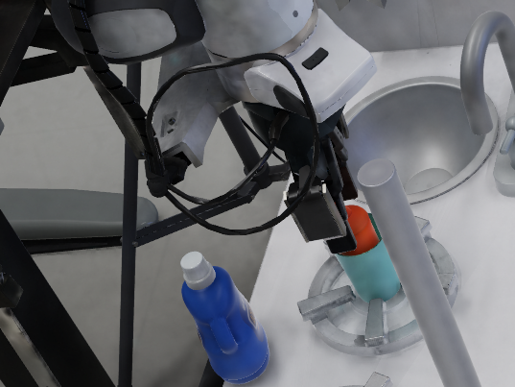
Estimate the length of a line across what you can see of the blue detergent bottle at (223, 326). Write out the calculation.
Physical size: about 5.0 cm
Edge pixels: (199, 338), (253, 313)
Size in pixels = sqrt((253 - 199)^2 + (338 - 313)^2) = 60 px
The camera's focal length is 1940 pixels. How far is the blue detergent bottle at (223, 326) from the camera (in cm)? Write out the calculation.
Distance = focal length * physical size / size in pixels = 1940 * 5.0 / 60 = 161.7 cm
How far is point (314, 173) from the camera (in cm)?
137.9
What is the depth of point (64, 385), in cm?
182.9
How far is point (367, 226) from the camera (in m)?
1.574
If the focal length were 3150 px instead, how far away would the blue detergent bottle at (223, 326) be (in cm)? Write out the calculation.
Distance = focal length * physical size / size in pixels = 3150 * 5.0 / 60 = 262.5 cm
